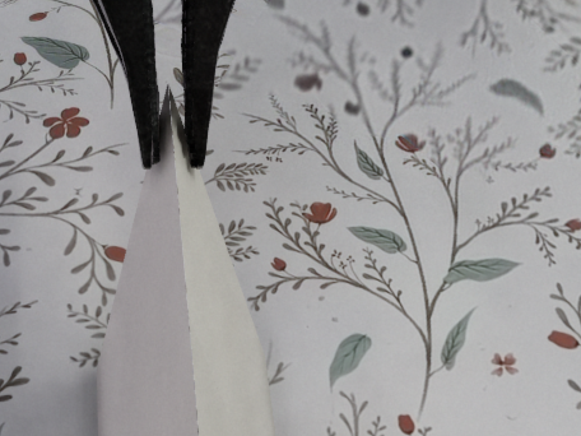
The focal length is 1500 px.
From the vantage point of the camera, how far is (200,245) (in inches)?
17.00

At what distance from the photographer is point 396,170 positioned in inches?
23.90

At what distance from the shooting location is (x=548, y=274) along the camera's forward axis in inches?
22.28

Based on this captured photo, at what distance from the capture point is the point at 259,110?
2.076 feet

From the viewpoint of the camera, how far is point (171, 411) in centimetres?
38.7

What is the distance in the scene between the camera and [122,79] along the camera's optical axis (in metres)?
0.646

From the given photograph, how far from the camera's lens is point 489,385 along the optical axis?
0.527 m

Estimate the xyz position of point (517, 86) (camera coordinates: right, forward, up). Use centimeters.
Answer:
(9.9, 64.8, 5.8)

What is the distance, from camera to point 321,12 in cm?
68.4

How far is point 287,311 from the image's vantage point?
551mm
